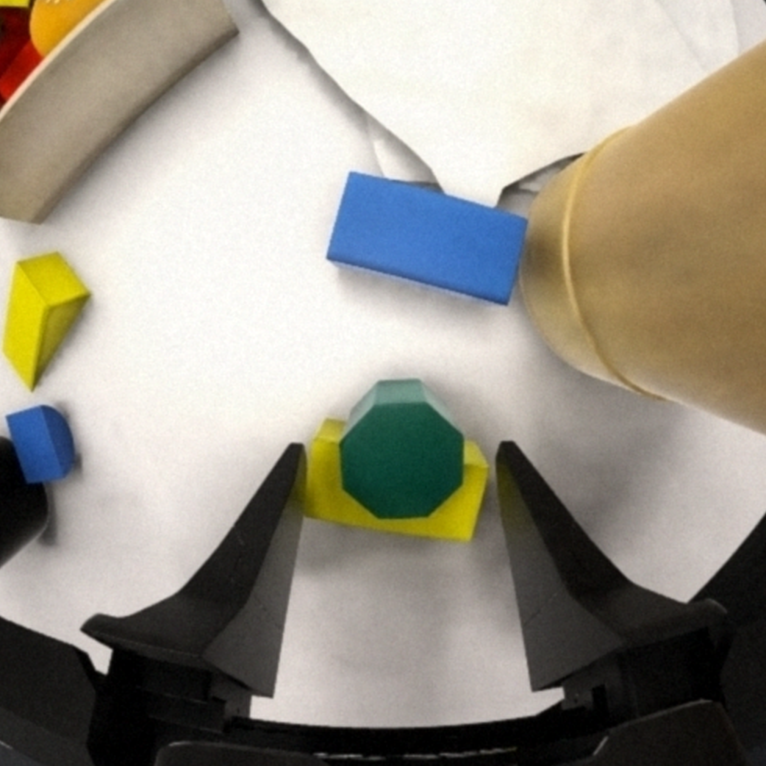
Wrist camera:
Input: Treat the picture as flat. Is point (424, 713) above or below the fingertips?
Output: Below.
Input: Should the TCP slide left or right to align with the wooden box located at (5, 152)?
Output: Left.
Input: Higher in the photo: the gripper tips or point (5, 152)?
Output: Point (5, 152).
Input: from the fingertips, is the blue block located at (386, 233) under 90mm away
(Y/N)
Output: Y.
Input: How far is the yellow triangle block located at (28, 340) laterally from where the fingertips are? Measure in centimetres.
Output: Left by 16.5cm.
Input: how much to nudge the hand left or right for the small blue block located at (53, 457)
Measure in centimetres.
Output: Left by 15.4cm.
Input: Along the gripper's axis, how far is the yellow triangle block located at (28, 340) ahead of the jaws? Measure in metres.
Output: 0.043m.
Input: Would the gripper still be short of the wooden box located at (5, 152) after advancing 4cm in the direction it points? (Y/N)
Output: Y.
